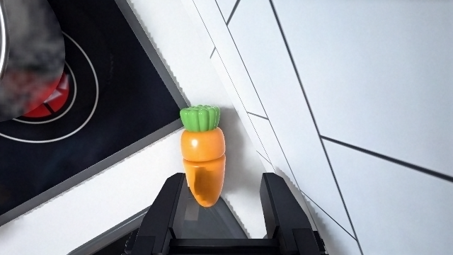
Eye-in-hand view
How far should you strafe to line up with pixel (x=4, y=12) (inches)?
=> left 3.8 in
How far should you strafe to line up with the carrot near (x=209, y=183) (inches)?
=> left 0.5 in
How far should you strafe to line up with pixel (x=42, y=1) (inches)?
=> left 4.4 in
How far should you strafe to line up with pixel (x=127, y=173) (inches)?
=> left 3.5 in
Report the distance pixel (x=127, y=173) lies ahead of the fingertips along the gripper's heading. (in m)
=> 0.029 m
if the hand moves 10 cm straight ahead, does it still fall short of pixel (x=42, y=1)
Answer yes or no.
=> no
